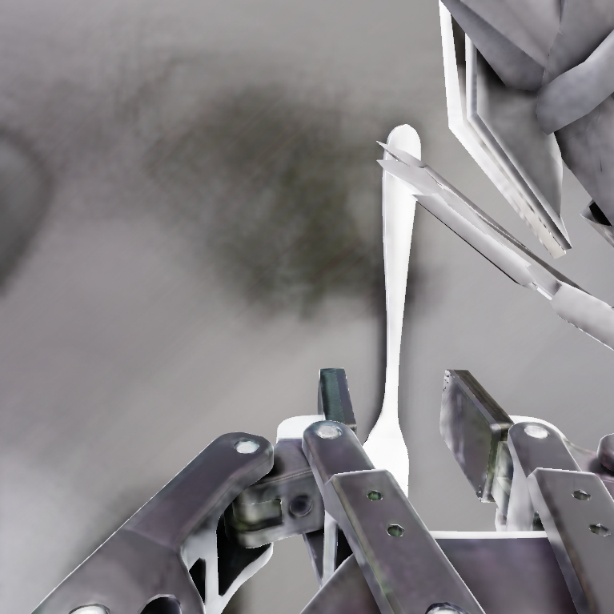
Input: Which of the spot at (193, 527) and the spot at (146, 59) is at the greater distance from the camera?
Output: The spot at (146, 59).
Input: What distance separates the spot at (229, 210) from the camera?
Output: Approximately 20.6 cm.
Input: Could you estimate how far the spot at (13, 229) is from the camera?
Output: Approximately 20.5 cm.
